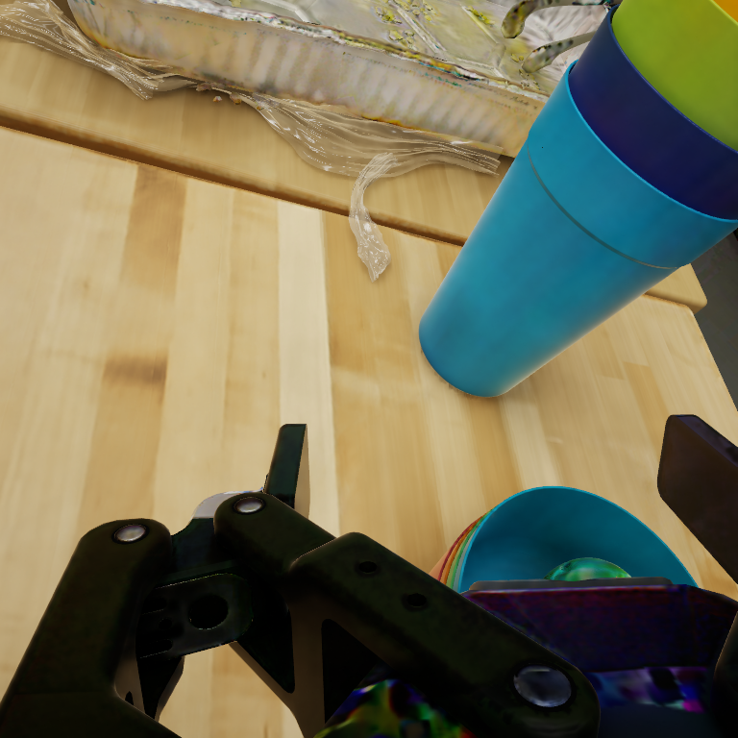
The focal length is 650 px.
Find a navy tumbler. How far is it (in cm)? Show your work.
Pixel: (618, 86)
Opposite edges: (588, 44), (727, 218)
Span in pixels = √((727 − 588)² + (218 − 44)²) = 223 px
Real span ≈ 8.2 cm
Distance = focal length × real span ÷ span in pixels = 650 × 8.2 ÷ 223 = 23.9 cm
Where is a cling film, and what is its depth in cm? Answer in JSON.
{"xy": [390, 153], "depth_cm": 44.4}
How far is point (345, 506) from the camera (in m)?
0.291
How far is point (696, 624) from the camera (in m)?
0.086
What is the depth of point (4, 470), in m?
0.242
